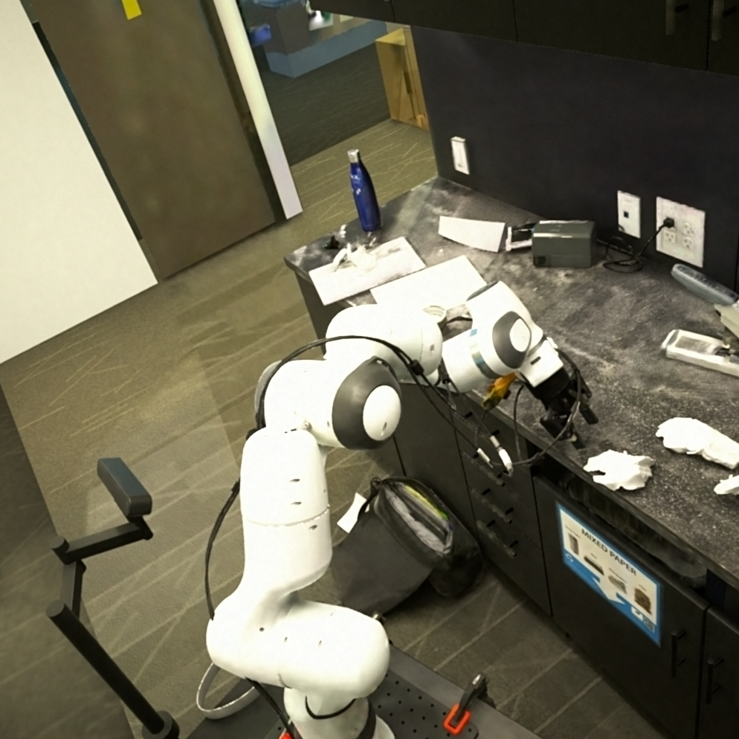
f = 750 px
I'm wondering how far the crumpled white sheet at column 628, row 473 is from the crumpled paper at column 731, row 451.
0.20 meters
Find the distance between point column 596, row 192 and the camera.
1.97 meters
Depth of the crumpled paper at column 731, row 451 from the viewer?
1.38 meters
What is the distance between the camera and the mixed paper sign at column 620, row 587?
1.60 meters
Depth of the crumpled white sheet at column 628, row 473 from the viewer?
1.36 meters
Camera-wise, the bag at column 407, row 520 or point column 679, row 653, which is closer?
Point column 679, row 653
How far does the camera sit from the white paper sheet at column 340, row 286?
2.18 meters
